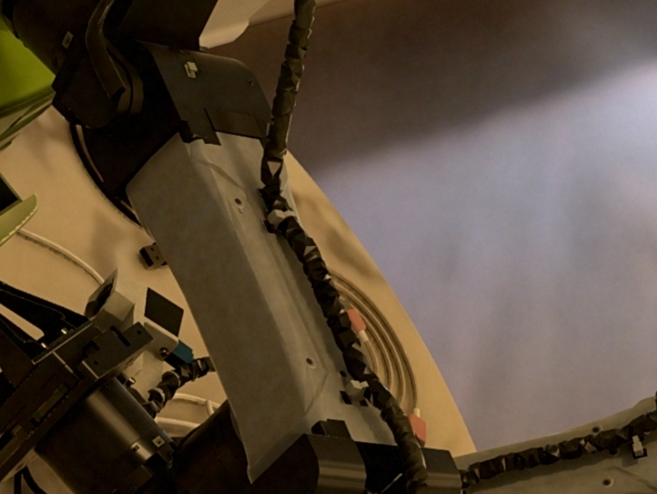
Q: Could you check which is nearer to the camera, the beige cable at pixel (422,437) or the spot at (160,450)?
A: the spot at (160,450)
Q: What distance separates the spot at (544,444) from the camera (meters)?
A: about 2.44m
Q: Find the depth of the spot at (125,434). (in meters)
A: about 2.41m
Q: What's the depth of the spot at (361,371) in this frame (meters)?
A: about 2.08m
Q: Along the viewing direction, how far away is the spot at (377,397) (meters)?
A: about 2.08m
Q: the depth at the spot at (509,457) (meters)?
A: about 2.42m
